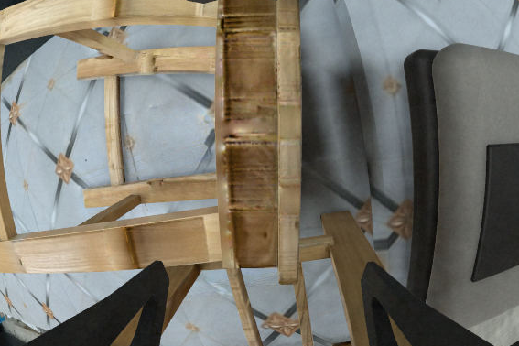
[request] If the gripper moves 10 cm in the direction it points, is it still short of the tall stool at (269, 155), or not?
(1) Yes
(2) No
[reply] (1)
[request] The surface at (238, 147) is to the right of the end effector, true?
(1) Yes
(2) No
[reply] (2)
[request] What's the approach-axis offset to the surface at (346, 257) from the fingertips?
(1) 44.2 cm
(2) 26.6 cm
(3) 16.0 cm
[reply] (3)
